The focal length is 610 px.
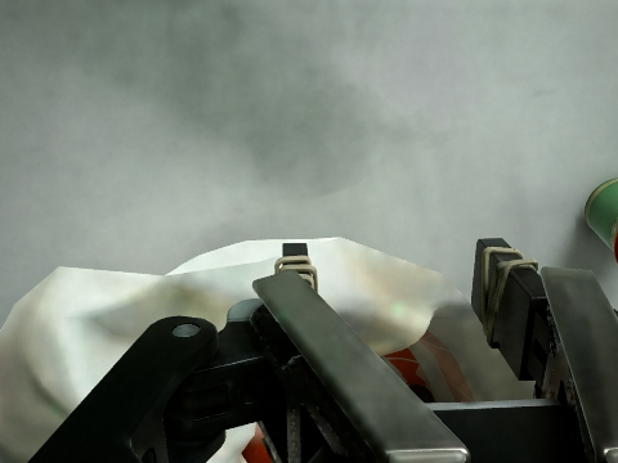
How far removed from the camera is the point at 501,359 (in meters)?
0.30

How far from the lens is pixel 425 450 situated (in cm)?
7.5

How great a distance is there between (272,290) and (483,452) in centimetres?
4.7

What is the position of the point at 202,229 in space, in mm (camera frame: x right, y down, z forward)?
(-63, -1, 359)

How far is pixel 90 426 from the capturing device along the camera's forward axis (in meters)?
0.09

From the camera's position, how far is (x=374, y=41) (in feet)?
1.06

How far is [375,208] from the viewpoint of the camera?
362 millimetres

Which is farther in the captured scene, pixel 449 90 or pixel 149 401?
pixel 449 90

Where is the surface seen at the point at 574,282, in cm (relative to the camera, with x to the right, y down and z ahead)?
(5.2, 1.0, 11.9)

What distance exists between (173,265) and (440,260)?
165 millimetres

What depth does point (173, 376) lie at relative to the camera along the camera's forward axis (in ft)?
0.34

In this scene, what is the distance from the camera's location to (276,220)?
14.20 inches

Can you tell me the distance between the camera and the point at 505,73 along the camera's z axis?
1.101ft

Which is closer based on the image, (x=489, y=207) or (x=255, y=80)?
(x=255, y=80)

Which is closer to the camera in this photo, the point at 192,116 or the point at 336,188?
the point at 192,116

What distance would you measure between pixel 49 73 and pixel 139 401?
271 millimetres

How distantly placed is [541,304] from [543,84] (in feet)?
0.79
